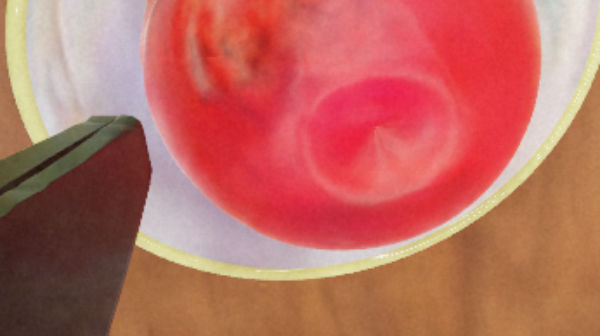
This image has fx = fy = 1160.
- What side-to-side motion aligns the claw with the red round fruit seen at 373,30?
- Left by 0.015 metres
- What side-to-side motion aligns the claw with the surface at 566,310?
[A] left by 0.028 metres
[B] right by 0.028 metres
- B
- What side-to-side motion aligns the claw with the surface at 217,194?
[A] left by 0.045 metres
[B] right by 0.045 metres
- A
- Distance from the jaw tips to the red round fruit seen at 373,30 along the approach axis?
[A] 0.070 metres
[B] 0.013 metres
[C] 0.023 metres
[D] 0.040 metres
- D
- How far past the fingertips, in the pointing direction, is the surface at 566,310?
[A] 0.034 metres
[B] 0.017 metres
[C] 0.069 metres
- C
